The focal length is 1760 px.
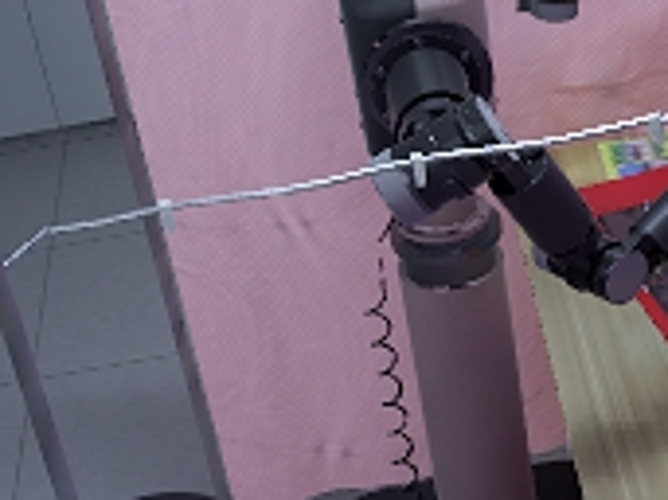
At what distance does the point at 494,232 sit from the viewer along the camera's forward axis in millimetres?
2511

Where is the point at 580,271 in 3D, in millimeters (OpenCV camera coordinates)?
(304, 27, 2165)

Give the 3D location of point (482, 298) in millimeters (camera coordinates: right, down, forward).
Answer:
(214, 71, 2531)

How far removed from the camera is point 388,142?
233.8 centimetres

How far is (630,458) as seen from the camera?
2275mm

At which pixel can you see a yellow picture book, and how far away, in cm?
[626,154], 294.6 cm

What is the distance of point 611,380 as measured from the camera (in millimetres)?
2426

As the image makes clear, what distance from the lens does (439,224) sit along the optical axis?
248.8 centimetres

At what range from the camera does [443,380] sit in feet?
8.544

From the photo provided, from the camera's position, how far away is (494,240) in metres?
2.504

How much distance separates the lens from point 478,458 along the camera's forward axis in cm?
267.0
